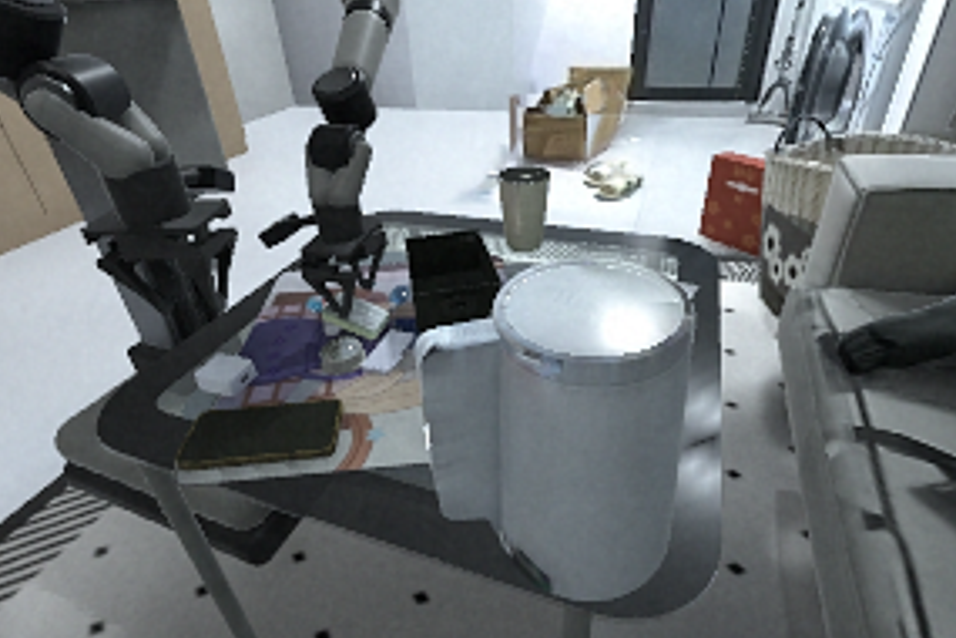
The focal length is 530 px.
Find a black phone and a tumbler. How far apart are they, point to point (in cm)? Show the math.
Black phone: at (276, 444), depth ≈ 54.5 cm
Tumbler: at (524, 206), depth ≈ 85.0 cm
Offset in the image plane ≈ 40.8 cm
Depth offset = 85.0 − 54.5 = 30.5 cm
Total distance = √(offset in the image plane² + depth offset²) = √(40.8² + 30.5²) = 50.9 cm
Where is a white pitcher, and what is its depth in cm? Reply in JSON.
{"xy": [571, 465], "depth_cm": 34.2}
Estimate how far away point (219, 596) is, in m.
0.702
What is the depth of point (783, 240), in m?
1.350
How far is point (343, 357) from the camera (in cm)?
65.1
